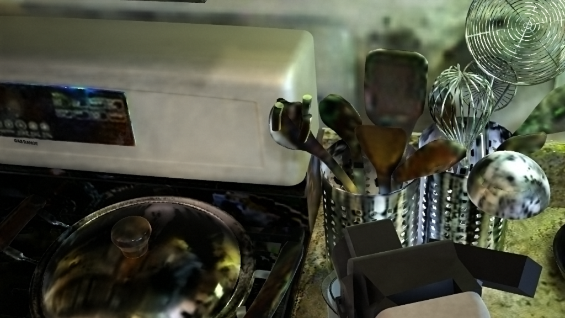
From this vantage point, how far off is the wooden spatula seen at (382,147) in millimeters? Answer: 851
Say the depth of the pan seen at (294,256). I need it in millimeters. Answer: 832
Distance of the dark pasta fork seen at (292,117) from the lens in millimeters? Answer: 813
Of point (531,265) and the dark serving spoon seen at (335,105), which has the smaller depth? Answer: point (531,265)
